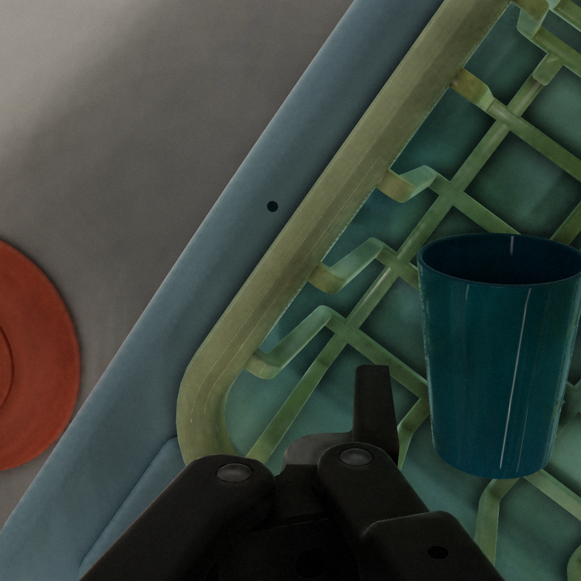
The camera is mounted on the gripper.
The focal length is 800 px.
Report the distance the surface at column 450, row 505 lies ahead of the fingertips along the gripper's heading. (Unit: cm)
4.4
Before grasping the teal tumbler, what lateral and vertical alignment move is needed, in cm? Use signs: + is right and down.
[+0.5, -0.1]
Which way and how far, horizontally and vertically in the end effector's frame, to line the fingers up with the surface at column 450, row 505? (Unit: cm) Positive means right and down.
[-0.2, +5.3]
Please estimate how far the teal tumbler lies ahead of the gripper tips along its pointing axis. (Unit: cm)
1.5
